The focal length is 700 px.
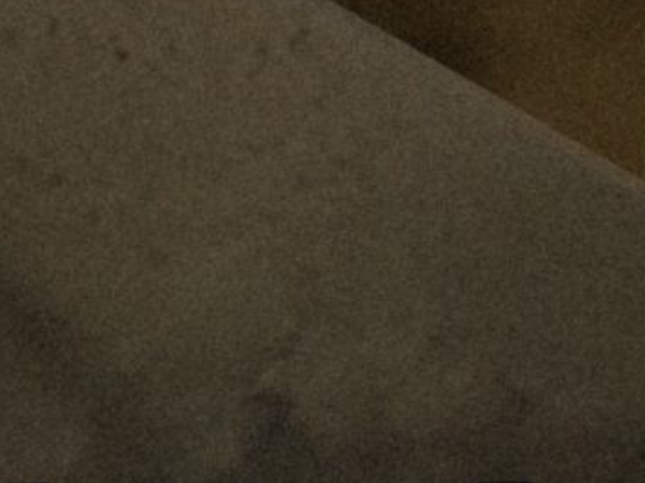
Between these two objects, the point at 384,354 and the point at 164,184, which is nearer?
the point at 164,184

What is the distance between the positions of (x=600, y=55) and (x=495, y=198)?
215 millimetres

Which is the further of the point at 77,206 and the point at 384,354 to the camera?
the point at 384,354

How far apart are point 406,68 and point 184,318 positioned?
0.235 feet

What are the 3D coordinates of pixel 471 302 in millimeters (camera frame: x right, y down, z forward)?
(32, 13, 161)

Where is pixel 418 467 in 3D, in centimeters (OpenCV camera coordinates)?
(2.4, 5.7, 18.4)

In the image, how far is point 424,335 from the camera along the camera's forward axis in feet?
0.54

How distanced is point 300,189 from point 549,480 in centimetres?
10.5

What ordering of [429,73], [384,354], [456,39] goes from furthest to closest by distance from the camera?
[456,39], [384,354], [429,73]

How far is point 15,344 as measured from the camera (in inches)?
6.08

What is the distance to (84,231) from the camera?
0.14 meters

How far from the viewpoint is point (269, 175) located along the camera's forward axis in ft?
0.46

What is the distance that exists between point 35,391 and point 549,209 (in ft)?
0.40

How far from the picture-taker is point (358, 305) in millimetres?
159

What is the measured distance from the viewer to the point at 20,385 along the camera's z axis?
0.525 feet

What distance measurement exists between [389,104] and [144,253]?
0.195 feet

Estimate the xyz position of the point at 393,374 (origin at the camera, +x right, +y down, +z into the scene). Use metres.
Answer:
(0.016, 0.031, 0.169)

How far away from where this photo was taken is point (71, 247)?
14.4 centimetres

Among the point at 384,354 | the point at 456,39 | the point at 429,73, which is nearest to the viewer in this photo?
the point at 429,73

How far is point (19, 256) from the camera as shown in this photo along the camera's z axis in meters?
0.14

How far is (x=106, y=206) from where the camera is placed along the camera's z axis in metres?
0.14

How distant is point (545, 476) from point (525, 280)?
0.06 metres

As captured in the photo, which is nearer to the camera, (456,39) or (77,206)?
(77,206)
